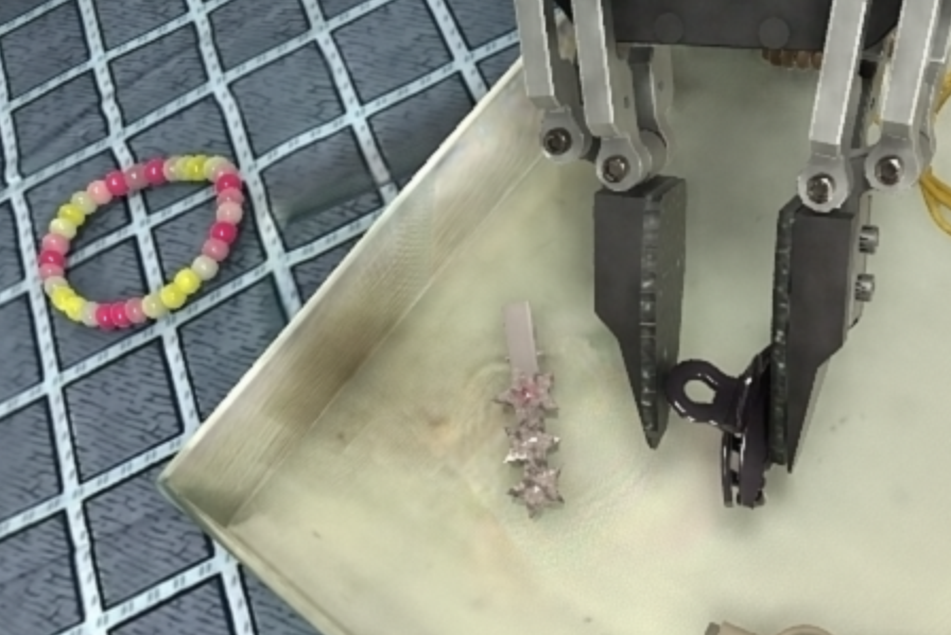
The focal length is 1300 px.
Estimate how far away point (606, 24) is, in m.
0.24
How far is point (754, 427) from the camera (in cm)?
27.7
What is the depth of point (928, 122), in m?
0.25
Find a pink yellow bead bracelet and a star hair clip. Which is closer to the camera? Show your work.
Pink yellow bead bracelet: at (221, 232), depth ≈ 39.2 cm
Star hair clip: at (527, 442), depth ≈ 33.0 cm
Depths: 33.0 < 39.2
Closer to the camera: star hair clip
